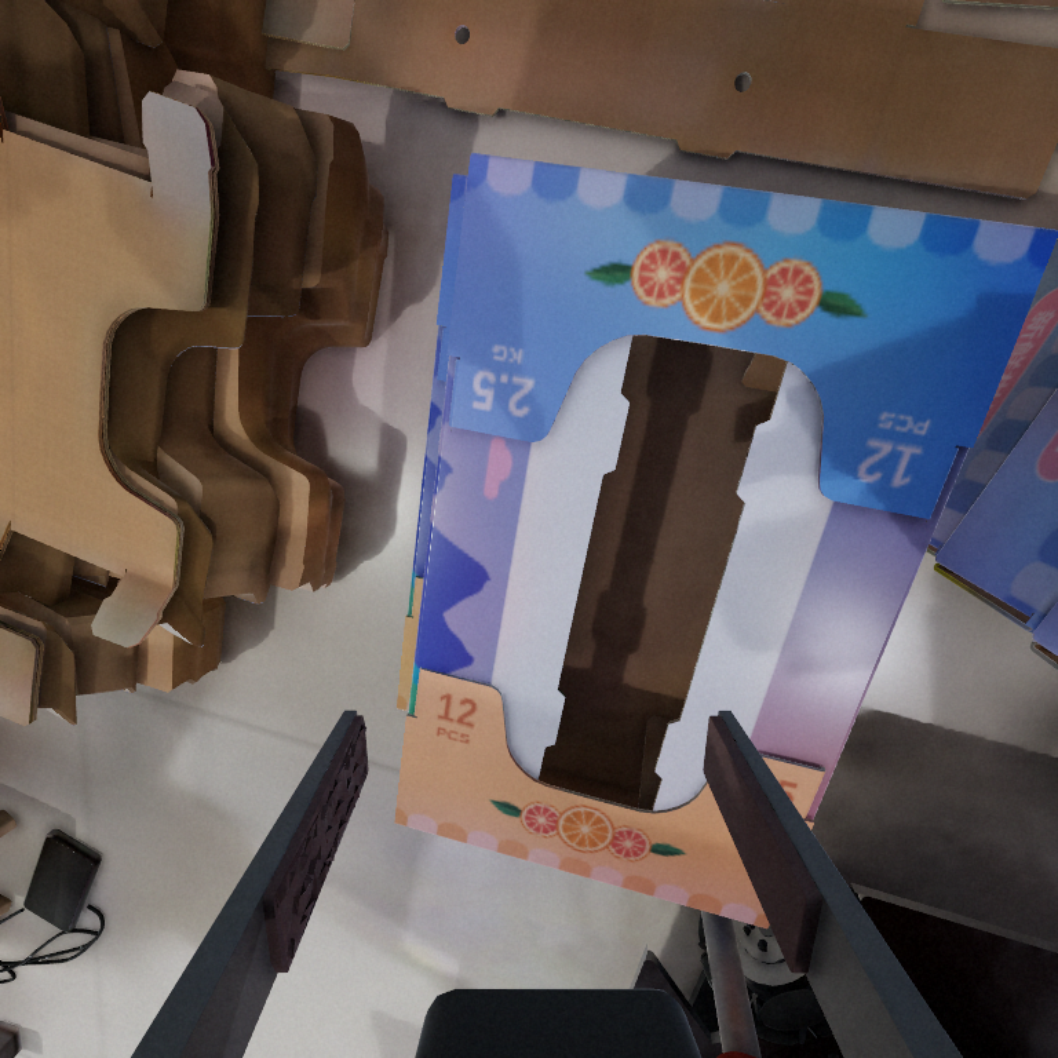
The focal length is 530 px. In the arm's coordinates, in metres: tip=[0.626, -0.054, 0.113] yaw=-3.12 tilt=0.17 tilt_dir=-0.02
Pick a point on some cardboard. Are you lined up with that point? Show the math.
Cardboard: at (54, 278)
Spot straight below the gripper: (577, 566)
Offset right in the image ≈ -0.316 m
Offset up in the image ≈ 0.155 m
Image right, in the arm's axes = (cos(yaw), sin(yaw)) = (cos(-3.12), sin(-3.12)) = (-1.000, -0.022)
Image up, in the arm's axes = (-sin(yaw), cos(yaw)) = (0.022, -1.000)
Move = offset right × image right + offset up × image up = -0.316 × (-1.000, -0.022) + 0.155 × (0.022, -1.000) = (0.319, -0.148) m
Goal = tip + move = (0.626, -0.054) + (0.319, -0.148) = (0.945, -0.202) m
Length of the move = √(0.319² + (-0.148)²) = 0.352 m
Lined up (within 0.02 m)? 0.352 ≥ 0.02, so no
